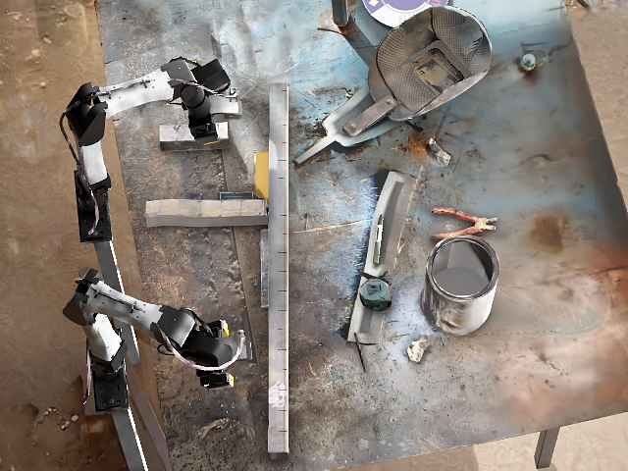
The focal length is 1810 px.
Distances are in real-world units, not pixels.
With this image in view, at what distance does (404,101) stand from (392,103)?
0.037 meters

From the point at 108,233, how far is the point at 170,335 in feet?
2.352

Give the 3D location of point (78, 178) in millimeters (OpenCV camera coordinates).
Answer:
(-586, -143, 4526)

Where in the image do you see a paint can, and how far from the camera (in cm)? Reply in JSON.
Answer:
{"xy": [460, 269], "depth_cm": 448.2}

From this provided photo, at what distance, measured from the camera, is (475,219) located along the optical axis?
14.907ft

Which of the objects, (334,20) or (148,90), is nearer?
(148,90)

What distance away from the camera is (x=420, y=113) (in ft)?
15.237

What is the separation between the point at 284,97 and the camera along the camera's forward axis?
4.683m

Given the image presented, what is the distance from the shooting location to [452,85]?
458.4 centimetres

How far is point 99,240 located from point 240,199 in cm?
37.0

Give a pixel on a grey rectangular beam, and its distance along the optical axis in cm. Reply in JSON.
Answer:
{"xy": [275, 146], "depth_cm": 461.6}

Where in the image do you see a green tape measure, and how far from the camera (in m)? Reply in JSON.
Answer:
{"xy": [375, 287], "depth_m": 4.440}

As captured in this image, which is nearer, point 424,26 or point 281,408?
point 281,408

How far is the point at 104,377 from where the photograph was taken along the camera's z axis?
434.5 cm

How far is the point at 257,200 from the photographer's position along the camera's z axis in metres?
4.529

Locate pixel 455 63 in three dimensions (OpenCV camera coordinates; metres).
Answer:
(0.372, -0.452, 4.762)

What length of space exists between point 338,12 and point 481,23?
0.382 meters

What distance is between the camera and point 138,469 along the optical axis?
194.59 inches

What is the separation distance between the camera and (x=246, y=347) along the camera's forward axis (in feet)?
13.237
